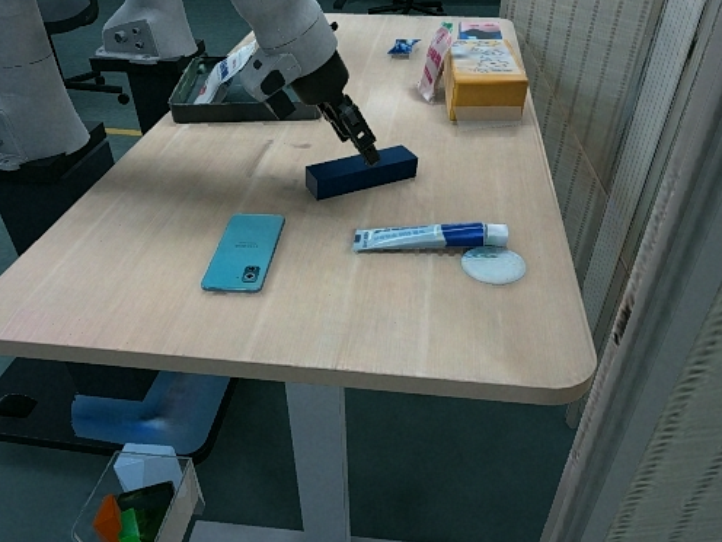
[request] Estimate how far from the lens the spot at (430, 313) is. (Unit: centimeters) No need to be exact. Tell me briefly.
[reply] About 65 centimetres.
[request] depth check: the yellow box near (470, 95) beyond the dark blue box near (338, 172)? Yes or no?
[reply] Yes.
[request] What's the camera's distance to the light blue phone near (255, 255), in centimeters? No need to be exact. Tell me briefly.
[reply] Its depth is about 73 centimetres.
[request] Can you see whether the spot at (708, 448) or the pale round disc near (481, 262) is farther from the camera? Tell me briefly.
[reply] The pale round disc near (481, 262) is more distant.
